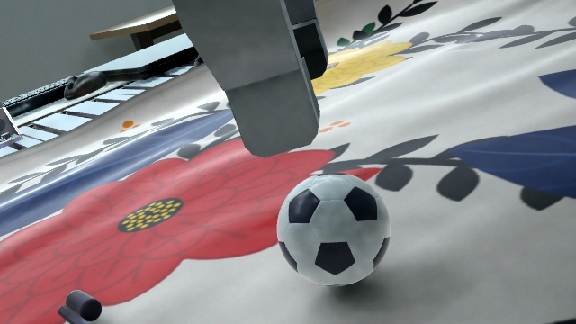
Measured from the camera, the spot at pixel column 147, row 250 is 12 inches away.
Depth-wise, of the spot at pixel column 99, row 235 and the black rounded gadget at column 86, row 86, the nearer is the spot at pixel column 99, row 235.
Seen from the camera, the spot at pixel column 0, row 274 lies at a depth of 13 inches.
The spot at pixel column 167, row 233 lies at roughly 12 inches from the camera.
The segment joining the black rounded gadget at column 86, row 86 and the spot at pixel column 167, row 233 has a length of 24 inches.
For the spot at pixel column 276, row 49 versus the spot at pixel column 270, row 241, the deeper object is the spot at pixel column 270, row 241.
